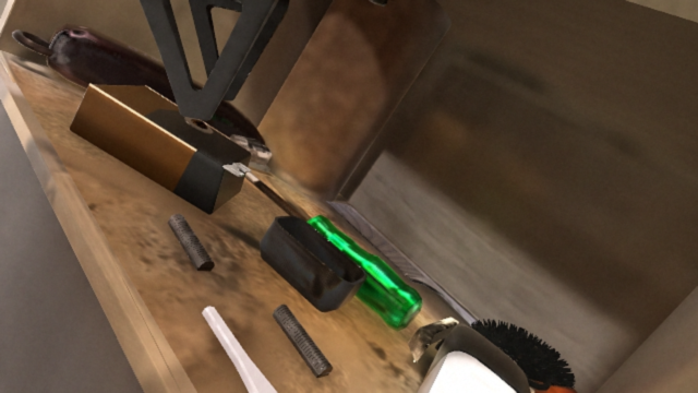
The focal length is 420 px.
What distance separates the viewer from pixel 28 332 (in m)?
0.173

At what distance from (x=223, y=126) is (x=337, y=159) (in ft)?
0.347

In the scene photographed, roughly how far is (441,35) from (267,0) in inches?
9.25

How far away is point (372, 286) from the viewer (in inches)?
9.37

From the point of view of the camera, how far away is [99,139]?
226 millimetres

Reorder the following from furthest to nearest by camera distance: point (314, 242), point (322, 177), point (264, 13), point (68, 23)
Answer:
point (322, 177) > point (68, 23) > point (314, 242) > point (264, 13)

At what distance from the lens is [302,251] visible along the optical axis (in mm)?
216

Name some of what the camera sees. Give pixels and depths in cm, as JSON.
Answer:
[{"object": "gray comb", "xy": [389, 251], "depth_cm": 38.0}, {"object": "black holder", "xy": [328, 272], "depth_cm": 21.1}, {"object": "small white brush", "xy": [217, 324], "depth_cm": 15.7}]

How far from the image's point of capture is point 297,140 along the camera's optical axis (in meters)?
0.373

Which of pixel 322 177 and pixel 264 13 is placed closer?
pixel 264 13

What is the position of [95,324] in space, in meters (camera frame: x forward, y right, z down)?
(0.145, -0.088, 0.044)

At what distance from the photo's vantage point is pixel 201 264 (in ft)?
0.603

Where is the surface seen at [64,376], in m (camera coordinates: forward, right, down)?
(0.151, -0.103, 0.065)

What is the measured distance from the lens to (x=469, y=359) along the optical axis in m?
0.179

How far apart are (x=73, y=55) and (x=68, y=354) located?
20.0 centimetres

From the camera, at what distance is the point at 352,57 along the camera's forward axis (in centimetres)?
35.4

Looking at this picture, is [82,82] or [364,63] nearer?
[82,82]

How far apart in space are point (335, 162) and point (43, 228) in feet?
0.793
